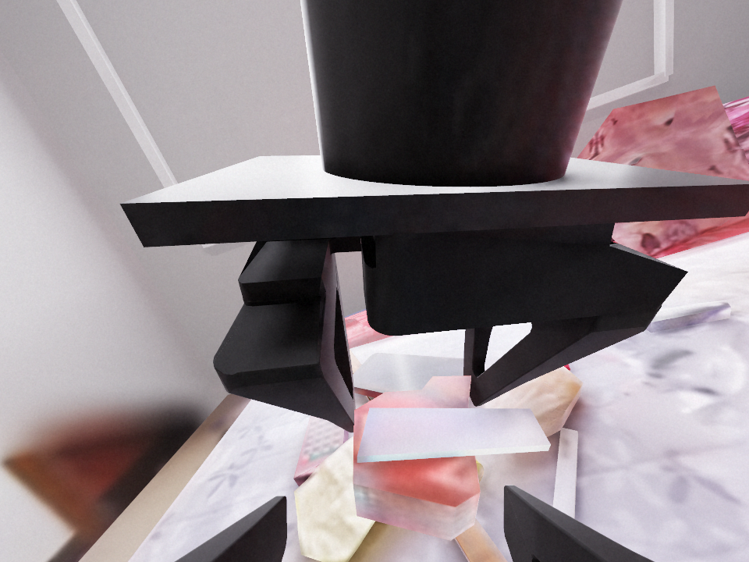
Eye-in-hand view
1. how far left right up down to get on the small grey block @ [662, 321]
Correction is 11.1 in right and 1.2 in up.
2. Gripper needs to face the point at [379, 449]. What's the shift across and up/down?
Correction is 0.2 in left and 0.5 in up.
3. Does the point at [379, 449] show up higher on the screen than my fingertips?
Yes.
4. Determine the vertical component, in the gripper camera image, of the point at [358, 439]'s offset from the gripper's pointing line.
The point at [358, 439] is 0.4 in up.
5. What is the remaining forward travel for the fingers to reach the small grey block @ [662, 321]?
Around 7.8 in to go.
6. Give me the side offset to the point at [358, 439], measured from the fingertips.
Probably 0.5 in left.
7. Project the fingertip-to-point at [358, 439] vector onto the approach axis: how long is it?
I'd say 0.8 in.
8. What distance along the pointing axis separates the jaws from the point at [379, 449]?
0.4 in.
